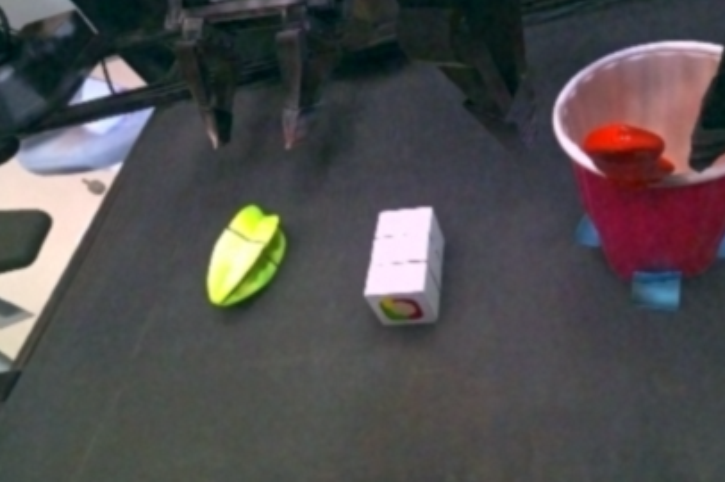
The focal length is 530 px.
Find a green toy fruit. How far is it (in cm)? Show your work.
Location: (231, 252)
Edge pixels: (226, 304), (251, 243)
Size in pixels = sqrt((251 - 226)**2 + (304 - 243)**2) = 66 px
Physical size ~ 4.7 cm
Distance = focal length * physical size / size in pixels = 530 * 4.7 / 66 = 37.7 cm
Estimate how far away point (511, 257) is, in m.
0.355
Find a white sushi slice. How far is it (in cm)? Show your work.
Location: (420, 297)
Edge pixels: (364, 296), (439, 291)
Size in pixels = sqrt((439 - 364)**2 + (296 - 291)**2) = 75 px
Physical size ~ 4.9 cm
Distance = focal length * physical size / size in pixels = 530 * 4.9 / 75 = 34.6 cm
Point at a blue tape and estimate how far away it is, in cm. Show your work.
Location: (643, 284)
Edge pixels: (654, 308), (657, 273)
Size in pixels = sqrt((657 - 654)**2 + (308 - 273)**2) = 35 px
Physical size ~ 2.1 cm
Distance = focal length * physical size / size in pixels = 530 * 2.1 / 35 = 31.8 cm
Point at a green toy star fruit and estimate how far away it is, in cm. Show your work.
Location: (258, 227)
Edge pixels: (239, 212), (285, 248)
Size in pixels = sqrt((285 - 239)**2 + (248 - 212)**2) = 58 px
Physical size ~ 4.5 cm
Distance = focal length * physical size / size in pixels = 530 * 4.5 / 58 = 41.1 cm
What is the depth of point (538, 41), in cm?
50.3
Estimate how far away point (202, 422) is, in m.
0.341
